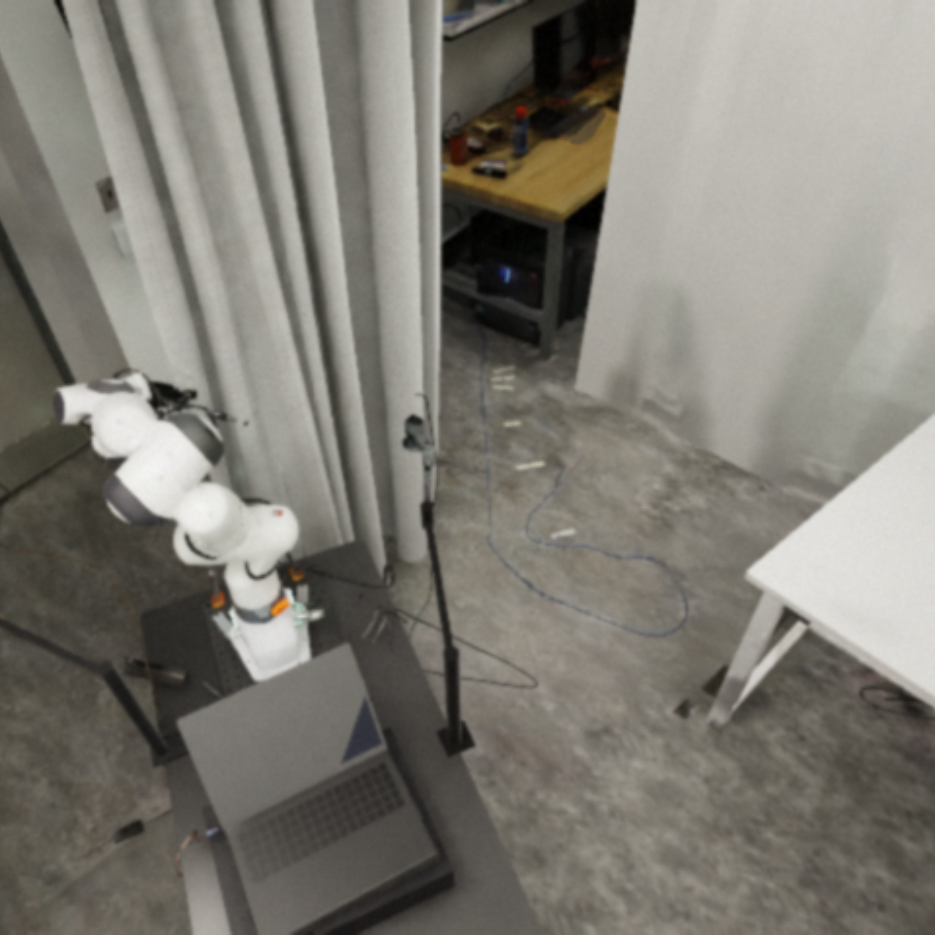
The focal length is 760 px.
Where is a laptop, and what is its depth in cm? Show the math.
Location: (345, 836)
Edge pixels: (254, 685), (352, 907)
Apparent size = √((352 − 254)² + (907 − 685)²) = 243 px
True size ≈ 41.3 cm
Depth = focal length × true size / apparent size = 760 × 41.3 / 243 = 129.2 cm
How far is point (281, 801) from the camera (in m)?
1.440
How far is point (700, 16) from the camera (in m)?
2.373
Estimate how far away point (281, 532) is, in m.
1.537
